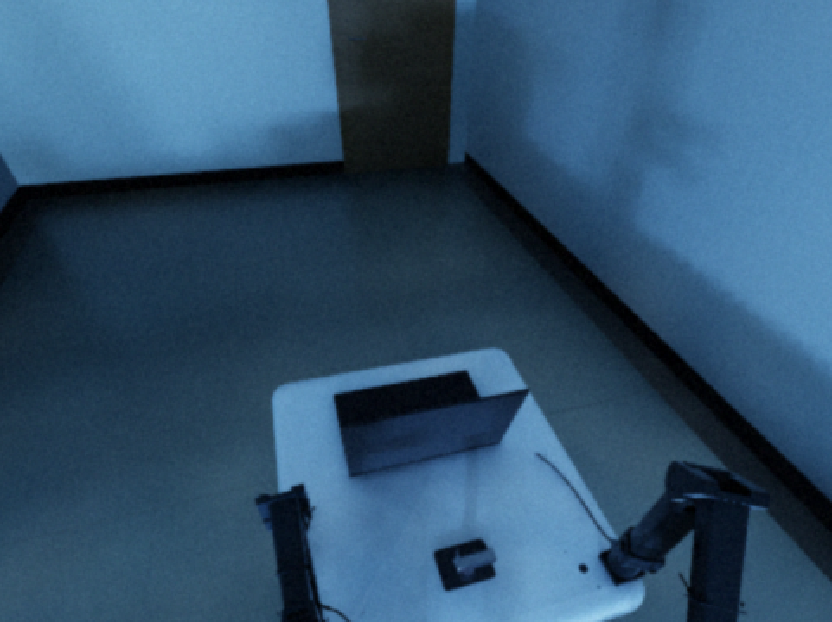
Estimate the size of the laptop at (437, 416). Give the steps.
Actual size ≈ 37.8 cm
Edge pixels: (340, 436), (524, 399)
Size in pixels = √((524 - 340)² + (436 - 399)²) = 188 px
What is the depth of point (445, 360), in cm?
138.2
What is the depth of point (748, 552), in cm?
178.8
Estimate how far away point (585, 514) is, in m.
1.046
